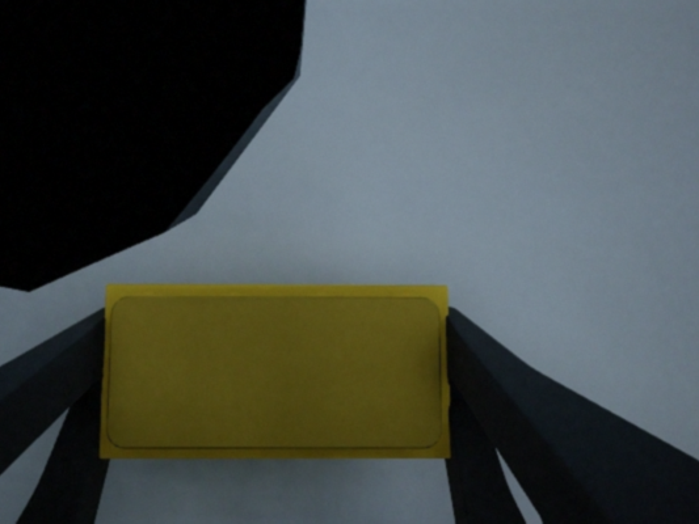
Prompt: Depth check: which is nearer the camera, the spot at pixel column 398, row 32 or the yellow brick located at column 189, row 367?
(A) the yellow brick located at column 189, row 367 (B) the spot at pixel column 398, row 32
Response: A

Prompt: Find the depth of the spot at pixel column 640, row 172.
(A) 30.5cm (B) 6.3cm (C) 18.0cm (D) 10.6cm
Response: C

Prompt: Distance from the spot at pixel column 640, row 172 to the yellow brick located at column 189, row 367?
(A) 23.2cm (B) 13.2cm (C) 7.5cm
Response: B

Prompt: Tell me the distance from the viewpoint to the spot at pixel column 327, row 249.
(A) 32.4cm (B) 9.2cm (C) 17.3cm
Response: C

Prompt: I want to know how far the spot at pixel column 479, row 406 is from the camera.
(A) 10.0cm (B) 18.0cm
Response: A

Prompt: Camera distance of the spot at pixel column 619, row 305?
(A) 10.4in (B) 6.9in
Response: B

